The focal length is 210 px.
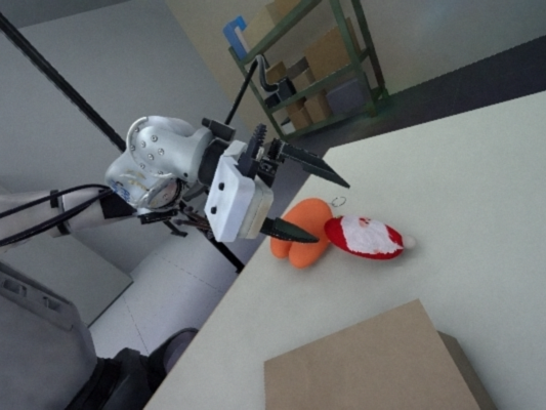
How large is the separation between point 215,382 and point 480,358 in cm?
23.5

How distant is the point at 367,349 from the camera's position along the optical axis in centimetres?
13.4

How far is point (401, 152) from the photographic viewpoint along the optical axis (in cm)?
36.2

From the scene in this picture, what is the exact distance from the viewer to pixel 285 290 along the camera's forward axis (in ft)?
0.89

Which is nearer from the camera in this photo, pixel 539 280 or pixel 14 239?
pixel 539 280

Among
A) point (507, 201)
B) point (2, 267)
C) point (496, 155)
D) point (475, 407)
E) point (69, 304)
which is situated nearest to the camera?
point (475, 407)

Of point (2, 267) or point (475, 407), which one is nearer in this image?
point (475, 407)

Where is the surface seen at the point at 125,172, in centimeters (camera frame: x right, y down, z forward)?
(-13.9, -3.0, 19.6)

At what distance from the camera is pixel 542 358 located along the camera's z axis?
0.427ft

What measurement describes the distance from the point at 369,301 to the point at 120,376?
46.3 cm

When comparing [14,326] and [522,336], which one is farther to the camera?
[14,326]

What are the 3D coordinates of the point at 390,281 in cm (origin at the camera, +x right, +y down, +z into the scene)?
(11.5, 7.5, 21.1)

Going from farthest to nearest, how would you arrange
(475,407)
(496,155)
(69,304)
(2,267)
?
(69,304) > (2,267) > (496,155) > (475,407)

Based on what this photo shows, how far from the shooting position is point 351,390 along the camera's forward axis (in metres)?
0.13

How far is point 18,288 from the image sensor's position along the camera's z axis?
295 millimetres

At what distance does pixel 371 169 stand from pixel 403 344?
301 mm

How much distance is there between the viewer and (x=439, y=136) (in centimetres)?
33.7

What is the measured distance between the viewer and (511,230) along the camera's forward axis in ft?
0.62

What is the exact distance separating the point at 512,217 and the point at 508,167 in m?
0.08

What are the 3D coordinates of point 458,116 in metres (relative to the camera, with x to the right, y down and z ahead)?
(0.300, -0.144, 0.351)

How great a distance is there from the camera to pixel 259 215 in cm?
14.8

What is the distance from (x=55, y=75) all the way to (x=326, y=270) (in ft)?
3.99

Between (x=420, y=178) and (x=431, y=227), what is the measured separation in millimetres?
90
